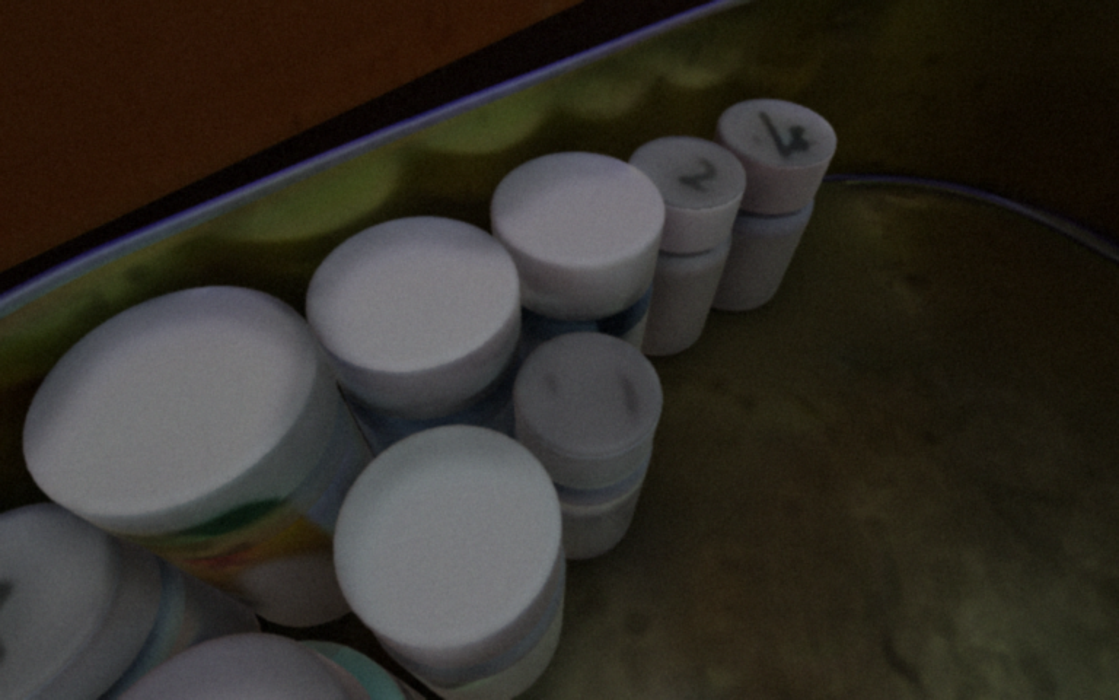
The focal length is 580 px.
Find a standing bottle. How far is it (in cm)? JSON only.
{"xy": [207, 474], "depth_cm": 6.7}
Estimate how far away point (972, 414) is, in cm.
14.5
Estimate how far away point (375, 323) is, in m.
0.09
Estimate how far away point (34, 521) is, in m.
0.08
